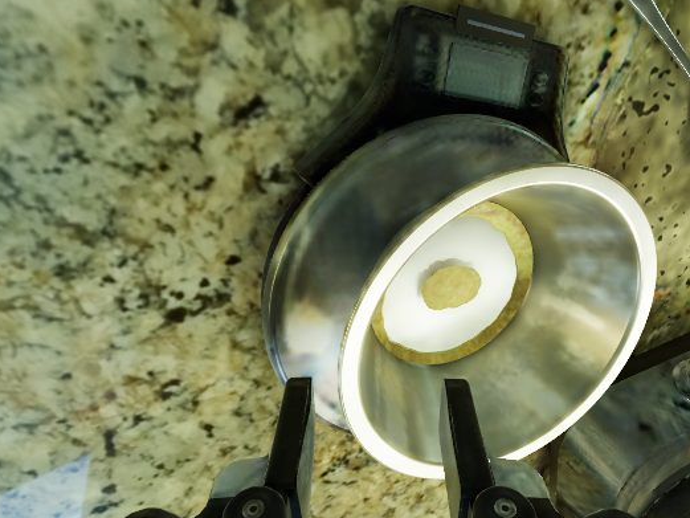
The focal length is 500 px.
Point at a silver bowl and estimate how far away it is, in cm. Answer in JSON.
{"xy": [526, 345], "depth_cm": 24.7}
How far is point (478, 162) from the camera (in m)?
0.212
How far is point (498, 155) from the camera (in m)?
0.214
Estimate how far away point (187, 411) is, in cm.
25.2
